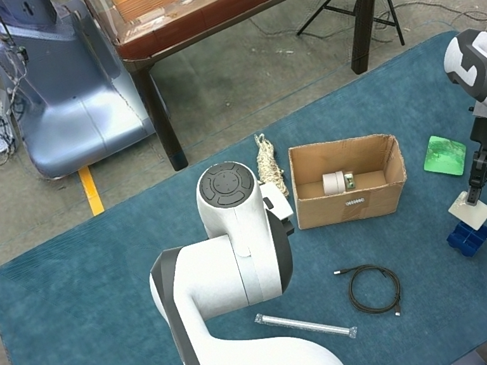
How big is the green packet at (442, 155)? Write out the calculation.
Real size ~ 8.9 cm
Edge pixels: (426, 152), (464, 159)
Size in the image = sqrt((464 - 426)**2 + (159 - 152)**2) = 39 px
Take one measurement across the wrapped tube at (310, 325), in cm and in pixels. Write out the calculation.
Real size ~ 21.5 cm
Edge pixels: (256, 317), (356, 332)
Size in the image = sqrt((356 - 256)**2 + (332 - 317)**2) = 101 px
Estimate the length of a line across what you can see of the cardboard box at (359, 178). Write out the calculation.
Real size ~ 24.5 cm
Edge pixels: (293, 189), (405, 171)
Size in the image = sqrt((405 - 293)**2 + (189 - 171)**2) = 113 px
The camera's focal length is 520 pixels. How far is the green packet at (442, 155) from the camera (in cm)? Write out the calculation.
Distance = focal length * real size / size in the image = 520 * 8.9 / 39 = 118.7 cm
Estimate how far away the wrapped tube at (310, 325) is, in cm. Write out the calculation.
Distance = focal length * real size / size in the image = 520 * 21.5 / 101 = 110.7 cm
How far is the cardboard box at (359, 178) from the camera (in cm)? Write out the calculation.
Distance = focal length * real size / size in the image = 520 * 24.5 / 113 = 112.7 cm
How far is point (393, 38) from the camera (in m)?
2.454
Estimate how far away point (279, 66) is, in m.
2.450
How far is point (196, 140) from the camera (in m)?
2.304
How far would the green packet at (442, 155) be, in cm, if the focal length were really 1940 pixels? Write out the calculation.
Distance = focal length * real size / size in the image = 1940 * 8.9 / 39 = 442.7 cm
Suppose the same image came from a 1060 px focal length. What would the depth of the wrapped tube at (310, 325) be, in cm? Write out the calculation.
Distance = focal length * real size / size in the image = 1060 * 21.5 / 101 = 225.6 cm
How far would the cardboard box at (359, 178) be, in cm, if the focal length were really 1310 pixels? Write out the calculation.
Distance = focal length * real size / size in the image = 1310 * 24.5 / 113 = 284.0 cm
